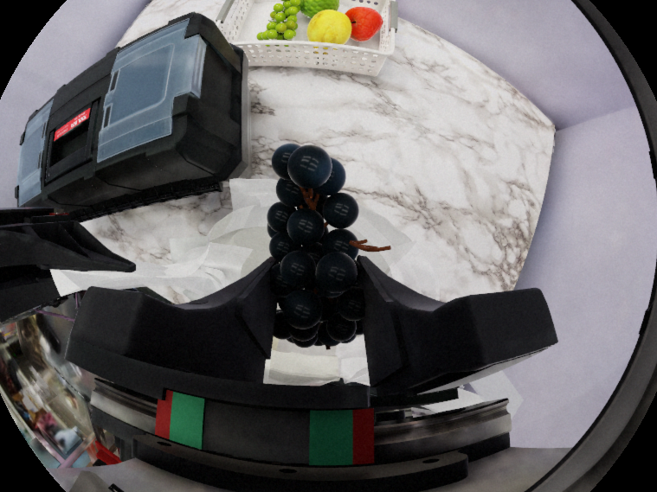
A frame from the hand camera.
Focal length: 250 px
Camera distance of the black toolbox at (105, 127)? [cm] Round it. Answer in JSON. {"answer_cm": 16}
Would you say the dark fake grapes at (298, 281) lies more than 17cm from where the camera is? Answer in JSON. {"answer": false}
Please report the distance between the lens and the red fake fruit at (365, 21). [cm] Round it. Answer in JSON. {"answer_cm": 28}
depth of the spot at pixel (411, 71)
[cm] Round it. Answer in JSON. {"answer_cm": 36}
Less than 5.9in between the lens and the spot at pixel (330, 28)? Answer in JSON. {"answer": false}
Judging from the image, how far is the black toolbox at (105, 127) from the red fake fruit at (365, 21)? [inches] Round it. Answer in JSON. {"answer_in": 16}
